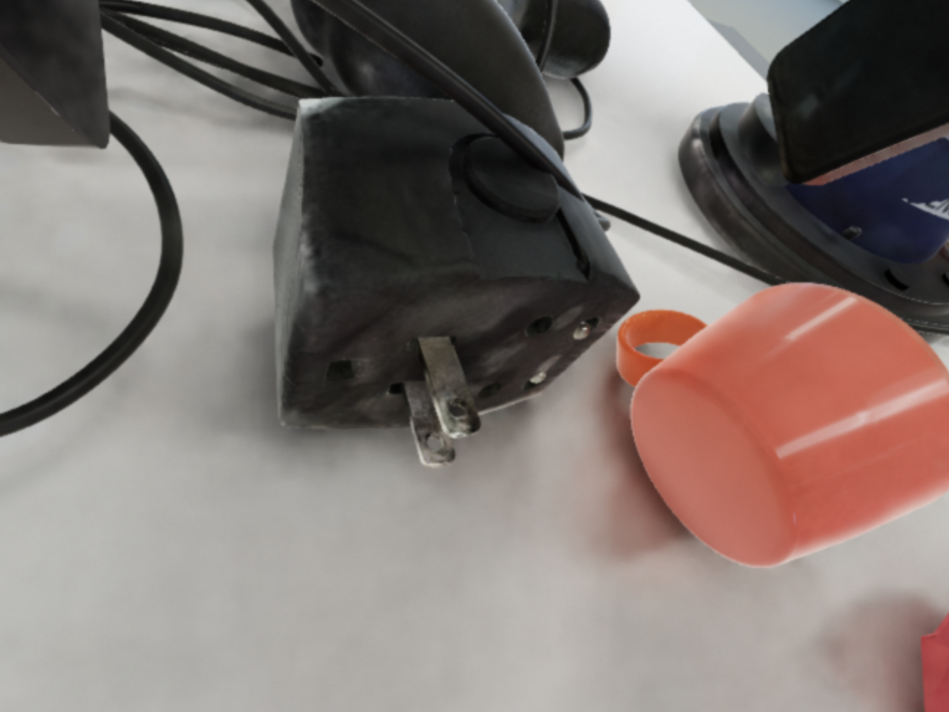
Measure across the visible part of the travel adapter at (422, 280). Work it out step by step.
Real size ≈ 7.0 cm
Edges: (272, 253), (621, 317)
Size in pixels = √((621 − 272)² + (317 − 253)²) = 355 px
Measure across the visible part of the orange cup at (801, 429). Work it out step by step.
Real size ≈ 5.4 cm
Edges: (767, 288), (829, 546)
Size in pixels = √((829 − 767)² + (546 − 288)²) = 265 px
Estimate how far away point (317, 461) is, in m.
0.10
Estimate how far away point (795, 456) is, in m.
0.08
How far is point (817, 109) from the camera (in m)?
0.07
